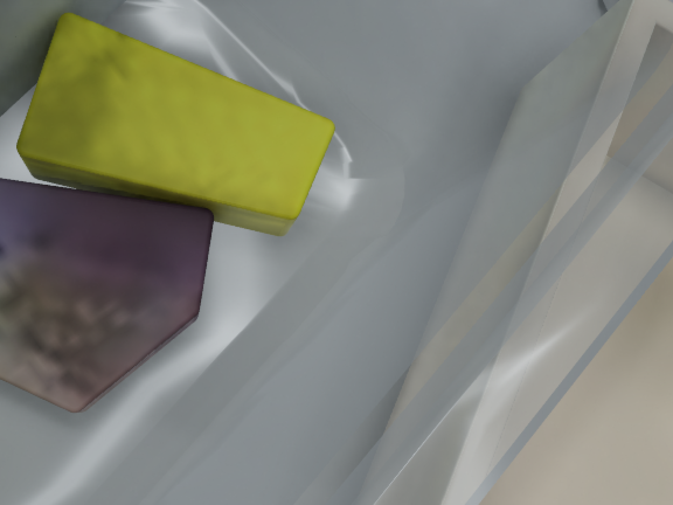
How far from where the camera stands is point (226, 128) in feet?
0.665

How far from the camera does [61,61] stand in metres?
0.200

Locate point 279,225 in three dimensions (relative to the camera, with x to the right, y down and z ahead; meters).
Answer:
(-0.011, -0.006, 0.210)

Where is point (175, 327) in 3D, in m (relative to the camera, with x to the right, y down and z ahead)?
(-0.031, 0.015, 0.203)

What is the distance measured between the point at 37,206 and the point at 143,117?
27 millimetres

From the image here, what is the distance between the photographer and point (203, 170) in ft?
0.659

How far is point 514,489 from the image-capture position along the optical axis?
8.76 inches

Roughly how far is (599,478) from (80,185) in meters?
0.127

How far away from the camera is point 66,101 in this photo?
19.9 cm

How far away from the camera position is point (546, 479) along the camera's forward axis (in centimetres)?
22.4

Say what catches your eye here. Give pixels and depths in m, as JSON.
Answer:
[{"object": "long yellow block", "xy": [127, 96], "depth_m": 0.201}]

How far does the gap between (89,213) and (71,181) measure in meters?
0.012

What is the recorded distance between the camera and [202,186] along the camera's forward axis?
20.0 cm

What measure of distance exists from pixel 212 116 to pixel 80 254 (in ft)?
0.121

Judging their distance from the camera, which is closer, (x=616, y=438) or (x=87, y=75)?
(x=87, y=75)

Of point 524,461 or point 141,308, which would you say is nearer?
point 141,308

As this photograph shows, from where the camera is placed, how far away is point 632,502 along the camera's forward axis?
226 millimetres
